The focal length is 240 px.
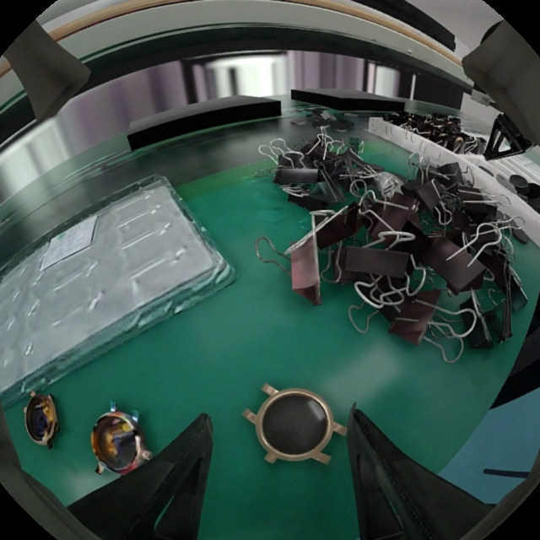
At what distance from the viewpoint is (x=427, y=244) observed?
14.4 centimetres

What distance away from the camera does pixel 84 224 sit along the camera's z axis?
238 millimetres

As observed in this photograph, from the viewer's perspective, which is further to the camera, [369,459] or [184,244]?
[184,244]

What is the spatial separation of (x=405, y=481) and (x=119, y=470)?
14.1cm

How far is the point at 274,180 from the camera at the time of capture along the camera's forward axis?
27.9cm

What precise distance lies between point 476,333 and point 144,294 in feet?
0.812

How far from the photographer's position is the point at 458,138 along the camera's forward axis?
11.71 inches

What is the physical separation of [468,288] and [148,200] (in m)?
0.325

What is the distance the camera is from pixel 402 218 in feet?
0.466

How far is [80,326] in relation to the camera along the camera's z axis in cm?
14.1

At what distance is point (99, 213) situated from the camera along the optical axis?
253mm

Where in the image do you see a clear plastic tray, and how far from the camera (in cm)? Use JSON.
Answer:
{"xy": [94, 267], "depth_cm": 18.4}

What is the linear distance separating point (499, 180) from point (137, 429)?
1.671 ft

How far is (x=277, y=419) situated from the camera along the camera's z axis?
112 millimetres

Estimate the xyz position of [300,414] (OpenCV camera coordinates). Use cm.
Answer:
(1.7, 7.9, 11.3)

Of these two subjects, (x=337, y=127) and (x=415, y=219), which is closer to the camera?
(x=415, y=219)

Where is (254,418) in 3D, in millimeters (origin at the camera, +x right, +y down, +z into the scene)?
(-8, 79, 110)

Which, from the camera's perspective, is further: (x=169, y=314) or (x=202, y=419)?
(x=169, y=314)
